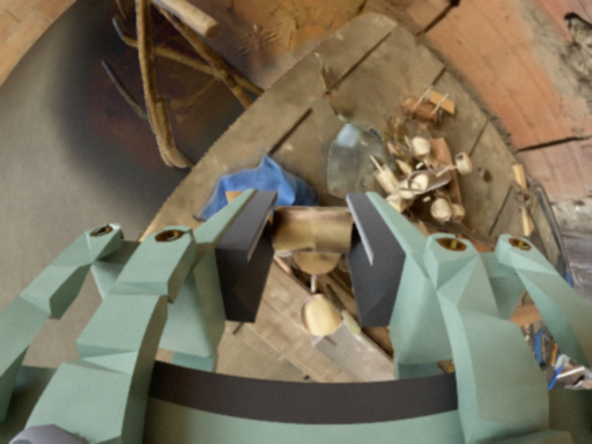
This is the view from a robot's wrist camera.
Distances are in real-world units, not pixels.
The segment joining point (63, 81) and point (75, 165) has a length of 0.599 m.
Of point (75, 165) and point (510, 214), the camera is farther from point (75, 165).
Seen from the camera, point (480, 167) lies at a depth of 0.329 m.
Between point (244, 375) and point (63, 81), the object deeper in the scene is point (63, 81).
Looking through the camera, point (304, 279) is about 0.291 m away.
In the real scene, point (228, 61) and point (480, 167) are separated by 1.220 m, point to point.
